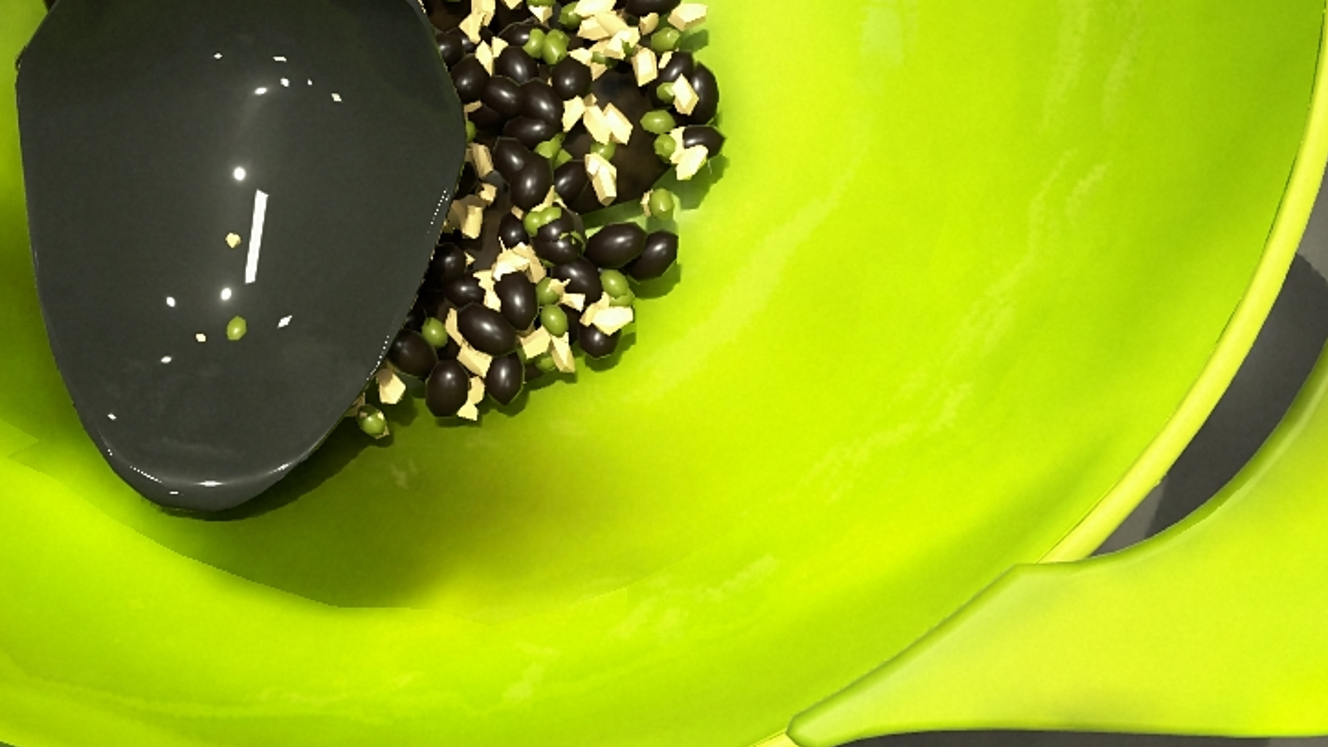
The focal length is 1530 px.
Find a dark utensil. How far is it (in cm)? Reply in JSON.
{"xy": [283, 66], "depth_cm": 20.8}
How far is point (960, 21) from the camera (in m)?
0.202
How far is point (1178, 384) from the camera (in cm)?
13.6
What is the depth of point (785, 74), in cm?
21.8
